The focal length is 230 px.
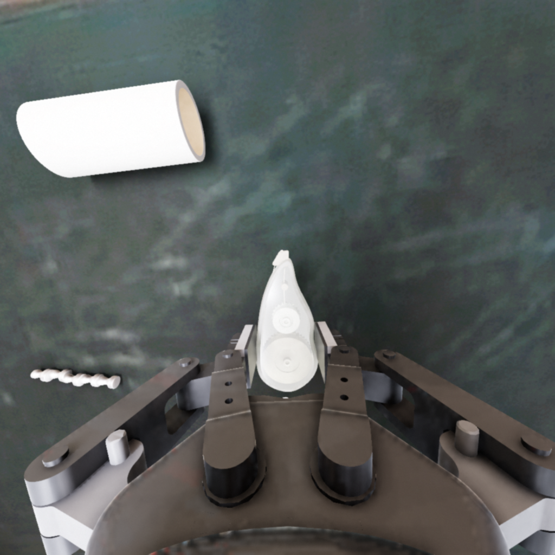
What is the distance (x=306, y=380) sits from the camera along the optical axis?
151 millimetres

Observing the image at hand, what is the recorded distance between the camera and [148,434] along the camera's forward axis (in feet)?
0.26

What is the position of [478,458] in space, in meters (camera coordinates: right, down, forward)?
(0.054, 0.049, 0.062)

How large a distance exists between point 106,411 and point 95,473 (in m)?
0.02

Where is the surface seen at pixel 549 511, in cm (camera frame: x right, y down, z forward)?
(6.2, 5.3, 5.3)

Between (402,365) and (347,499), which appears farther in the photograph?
(402,365)

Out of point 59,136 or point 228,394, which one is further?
point 59,136

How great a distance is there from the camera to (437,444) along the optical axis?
0.250 feet

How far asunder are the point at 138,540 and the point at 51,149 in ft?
0.66

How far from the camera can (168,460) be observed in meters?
0.06

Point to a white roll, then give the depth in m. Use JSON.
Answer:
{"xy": [149, 142], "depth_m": 0.144}

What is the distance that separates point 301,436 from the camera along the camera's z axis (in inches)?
2.56

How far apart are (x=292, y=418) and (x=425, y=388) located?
0.05 metres

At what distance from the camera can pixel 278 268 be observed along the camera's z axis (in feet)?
0.45

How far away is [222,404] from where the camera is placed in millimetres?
71

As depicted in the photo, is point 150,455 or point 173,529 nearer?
point 173,529

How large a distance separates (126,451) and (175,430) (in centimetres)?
2.7

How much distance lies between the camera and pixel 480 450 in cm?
6.3

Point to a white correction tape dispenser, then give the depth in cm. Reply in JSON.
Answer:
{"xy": [298, 363], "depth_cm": 14.9}
